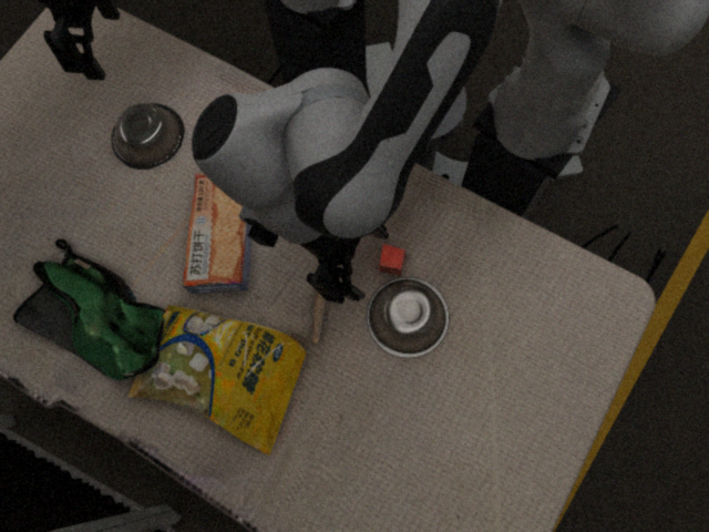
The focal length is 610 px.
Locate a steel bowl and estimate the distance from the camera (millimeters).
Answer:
(402,303), 945 millimeters

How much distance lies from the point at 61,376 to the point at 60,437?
80.4 cm

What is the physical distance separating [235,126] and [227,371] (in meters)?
0.46

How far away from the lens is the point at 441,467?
91.4cm

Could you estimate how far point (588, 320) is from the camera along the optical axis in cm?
97.2

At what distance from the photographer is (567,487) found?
900 millimetres

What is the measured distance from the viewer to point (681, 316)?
169.1 centimetres

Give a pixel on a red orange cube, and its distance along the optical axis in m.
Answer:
(394,266), 0.973 m

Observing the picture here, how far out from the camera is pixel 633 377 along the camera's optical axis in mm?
1646

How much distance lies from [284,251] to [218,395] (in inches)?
10.19

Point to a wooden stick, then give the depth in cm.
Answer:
[318,305], 97.9 cm

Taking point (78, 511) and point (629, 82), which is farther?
point (629, 82)

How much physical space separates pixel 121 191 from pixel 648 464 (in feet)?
4.68

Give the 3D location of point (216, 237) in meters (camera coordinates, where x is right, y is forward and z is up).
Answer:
(-0.221, 0.983, 0.045)

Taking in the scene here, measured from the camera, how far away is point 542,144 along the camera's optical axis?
1.01 m

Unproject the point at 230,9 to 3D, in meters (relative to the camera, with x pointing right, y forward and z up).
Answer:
(-0.414, 2.050, 0.859)

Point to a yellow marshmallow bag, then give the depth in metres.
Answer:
(206,361), 0.922 metres

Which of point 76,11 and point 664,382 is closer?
point 76,11

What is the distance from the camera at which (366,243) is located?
102.4cm

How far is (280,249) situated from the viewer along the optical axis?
1.02 m

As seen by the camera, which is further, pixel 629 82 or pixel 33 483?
pixel 629 82
